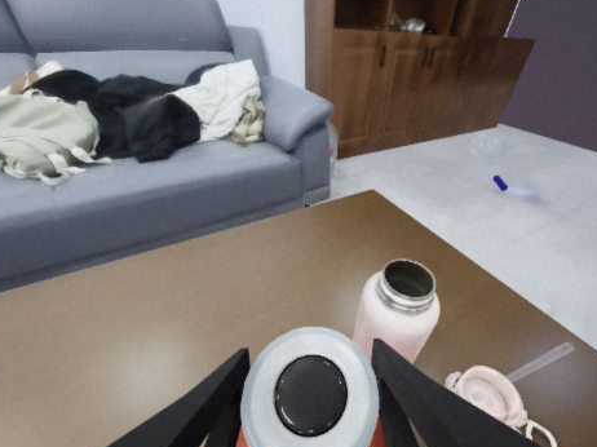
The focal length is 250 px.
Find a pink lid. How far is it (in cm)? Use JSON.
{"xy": [471, 388], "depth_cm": 32.8}
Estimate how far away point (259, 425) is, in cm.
8.7
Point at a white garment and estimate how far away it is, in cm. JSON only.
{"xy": [216, 115], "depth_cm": 113.5}
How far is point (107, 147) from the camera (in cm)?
90.7
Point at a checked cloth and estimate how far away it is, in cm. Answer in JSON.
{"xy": [253, 123], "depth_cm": 113.2}
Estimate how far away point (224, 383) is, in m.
0.075
